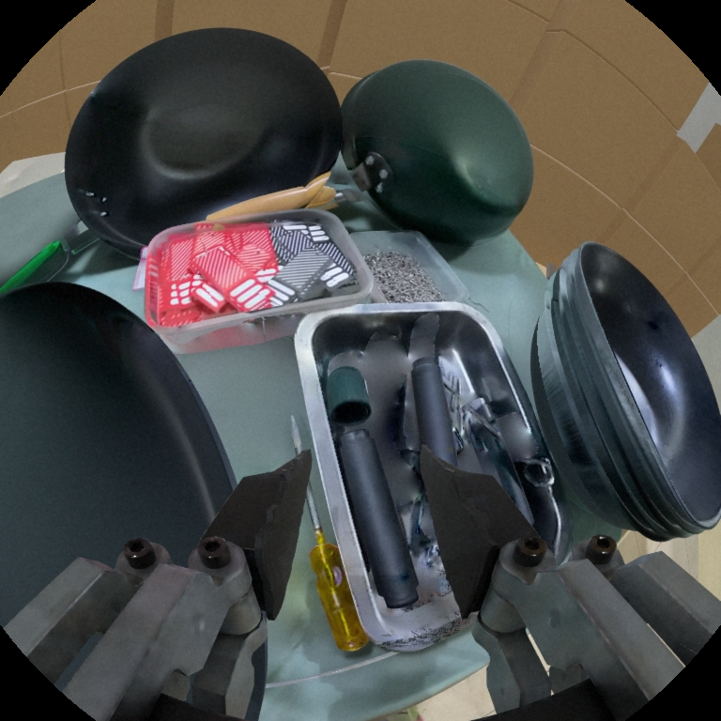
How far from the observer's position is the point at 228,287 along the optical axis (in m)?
0.220

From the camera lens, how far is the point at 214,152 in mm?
321

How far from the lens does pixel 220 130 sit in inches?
12.40

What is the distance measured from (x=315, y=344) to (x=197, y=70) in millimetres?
440

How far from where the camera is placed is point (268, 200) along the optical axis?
285 mm

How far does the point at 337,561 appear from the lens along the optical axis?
6.34 inches

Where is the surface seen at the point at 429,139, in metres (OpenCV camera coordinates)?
(0.078, -0.250, 0.280)

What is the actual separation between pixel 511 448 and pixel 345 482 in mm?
151

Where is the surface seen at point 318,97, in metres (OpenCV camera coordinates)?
(-0.055, -0.345, 0.298)

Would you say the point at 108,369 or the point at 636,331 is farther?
the point at 636,331

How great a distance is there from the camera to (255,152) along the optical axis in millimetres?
344

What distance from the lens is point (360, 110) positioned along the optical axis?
0.287 m

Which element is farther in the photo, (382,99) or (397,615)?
(382,99)

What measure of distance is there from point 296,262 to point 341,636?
282mm

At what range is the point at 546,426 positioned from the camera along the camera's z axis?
0.227 m

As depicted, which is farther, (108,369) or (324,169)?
(324,169)

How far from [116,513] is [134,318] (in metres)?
0.131
